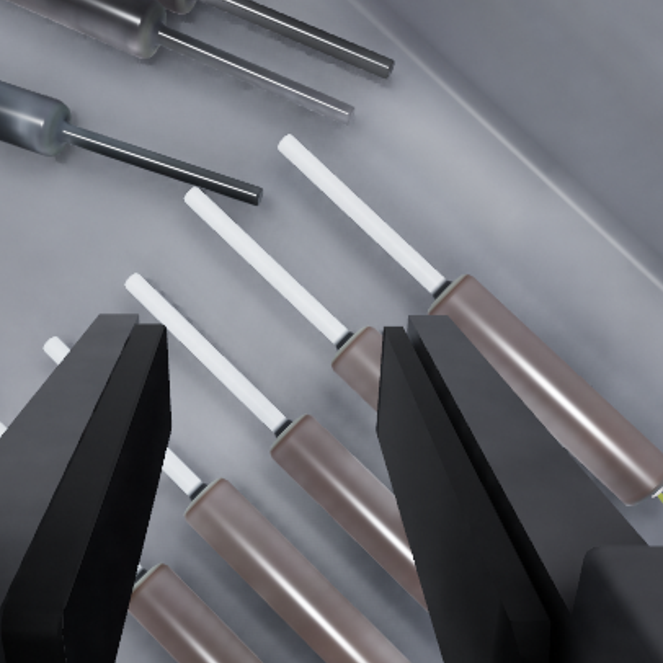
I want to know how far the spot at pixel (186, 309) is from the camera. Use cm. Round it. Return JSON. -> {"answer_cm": 14}
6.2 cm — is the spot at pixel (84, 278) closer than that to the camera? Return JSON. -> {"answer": false}
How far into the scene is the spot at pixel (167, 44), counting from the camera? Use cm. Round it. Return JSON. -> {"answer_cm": 14}
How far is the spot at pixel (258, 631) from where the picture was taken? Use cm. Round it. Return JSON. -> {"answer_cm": 14}
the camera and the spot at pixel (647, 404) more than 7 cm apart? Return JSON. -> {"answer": true}
